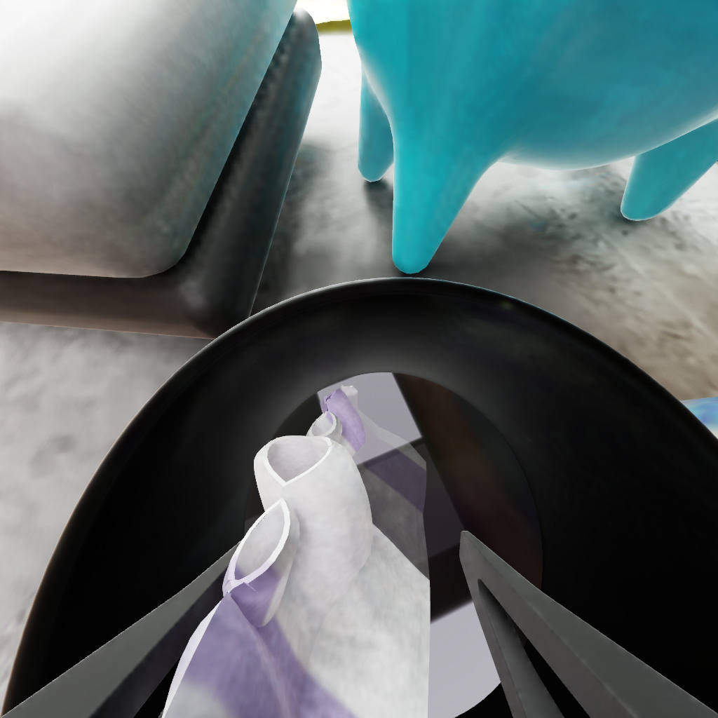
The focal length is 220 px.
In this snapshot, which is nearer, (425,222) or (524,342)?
(524,342)

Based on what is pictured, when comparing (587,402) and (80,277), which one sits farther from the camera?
(80,277)

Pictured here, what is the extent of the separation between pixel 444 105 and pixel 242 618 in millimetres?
269

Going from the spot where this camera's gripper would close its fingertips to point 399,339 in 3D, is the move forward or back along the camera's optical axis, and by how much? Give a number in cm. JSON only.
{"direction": "forward", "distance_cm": 3.8}

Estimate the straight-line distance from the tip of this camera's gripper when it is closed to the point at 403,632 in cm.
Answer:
5.9

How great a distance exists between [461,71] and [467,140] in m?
0.037

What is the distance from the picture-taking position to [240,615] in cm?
6.0

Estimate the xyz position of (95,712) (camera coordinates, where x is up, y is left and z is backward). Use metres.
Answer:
(-0.062, 0.046, -0.038)

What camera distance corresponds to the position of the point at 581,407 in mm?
104

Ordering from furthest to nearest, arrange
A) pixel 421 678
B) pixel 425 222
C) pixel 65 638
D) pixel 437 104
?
pixel 425 222 > pixel 437 104 > pixel 421 678 > pixel 65 638

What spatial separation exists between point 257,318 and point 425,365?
11.4cm

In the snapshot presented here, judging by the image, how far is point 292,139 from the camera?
257mm

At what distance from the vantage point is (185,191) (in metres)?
0.136

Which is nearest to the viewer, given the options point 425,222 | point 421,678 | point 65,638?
point 65,638

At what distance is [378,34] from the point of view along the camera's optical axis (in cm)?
14.1

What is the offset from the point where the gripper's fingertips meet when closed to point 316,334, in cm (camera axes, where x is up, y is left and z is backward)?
(9.5, 2.4, -2.1)

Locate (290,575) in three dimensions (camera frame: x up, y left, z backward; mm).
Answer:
(-92, 29, -92)

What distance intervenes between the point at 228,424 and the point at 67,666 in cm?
8.4

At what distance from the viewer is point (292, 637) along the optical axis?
87mm

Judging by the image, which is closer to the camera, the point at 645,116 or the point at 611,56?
the point at 611,56

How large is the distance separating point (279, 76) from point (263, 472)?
39.7 cm

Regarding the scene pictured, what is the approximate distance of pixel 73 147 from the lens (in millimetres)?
92

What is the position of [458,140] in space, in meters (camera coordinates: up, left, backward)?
(0.159, -0.072, -0.158)

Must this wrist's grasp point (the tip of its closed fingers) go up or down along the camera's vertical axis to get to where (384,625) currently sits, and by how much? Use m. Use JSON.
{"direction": "down", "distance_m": 0.047}

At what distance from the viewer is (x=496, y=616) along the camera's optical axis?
0.249 feet

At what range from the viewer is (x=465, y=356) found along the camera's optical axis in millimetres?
133

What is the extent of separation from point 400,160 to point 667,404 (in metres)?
0.233
